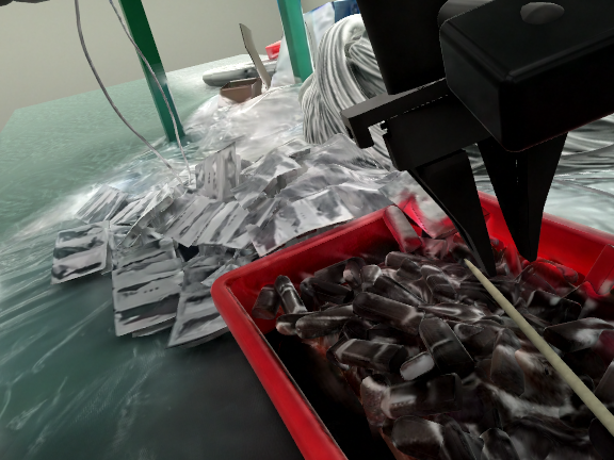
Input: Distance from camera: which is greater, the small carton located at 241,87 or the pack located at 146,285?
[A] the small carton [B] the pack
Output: A
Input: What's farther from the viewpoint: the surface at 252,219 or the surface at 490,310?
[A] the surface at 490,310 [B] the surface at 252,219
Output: B
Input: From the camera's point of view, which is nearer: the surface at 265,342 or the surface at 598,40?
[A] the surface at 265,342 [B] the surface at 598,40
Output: B
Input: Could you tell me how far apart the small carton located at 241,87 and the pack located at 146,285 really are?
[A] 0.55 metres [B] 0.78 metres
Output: B
